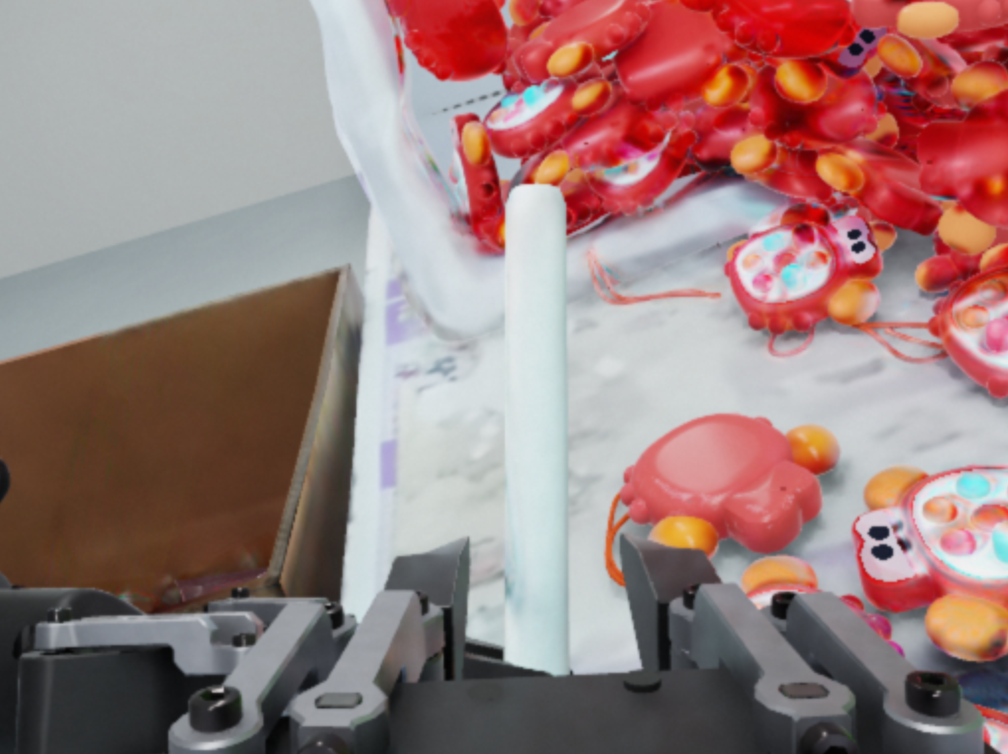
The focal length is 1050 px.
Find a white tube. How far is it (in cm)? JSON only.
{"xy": [543, 475], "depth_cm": 25.0}
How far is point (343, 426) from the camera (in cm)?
73.7
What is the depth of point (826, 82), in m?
0.674
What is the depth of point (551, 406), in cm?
25.3
